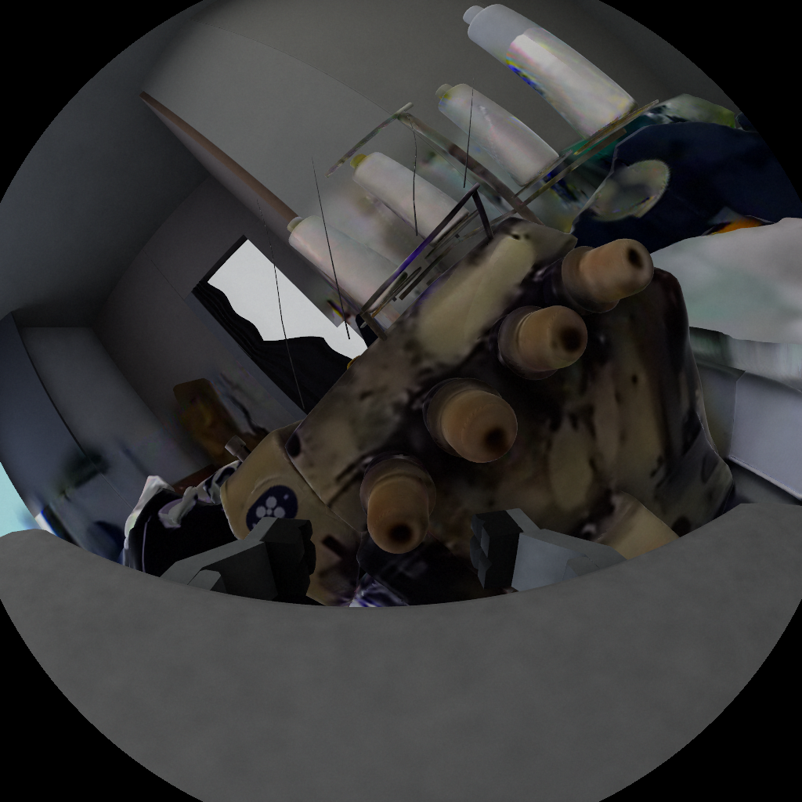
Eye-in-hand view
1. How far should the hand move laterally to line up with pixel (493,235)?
right 4.9 centimetres
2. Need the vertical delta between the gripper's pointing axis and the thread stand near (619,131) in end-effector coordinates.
up 31.5 centimetres
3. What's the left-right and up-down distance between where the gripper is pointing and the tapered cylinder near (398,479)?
right 0.2 centimetres; up 1.5 centimetres
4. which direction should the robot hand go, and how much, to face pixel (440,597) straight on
right 2.3 centimetres; down 5.6 centimetres
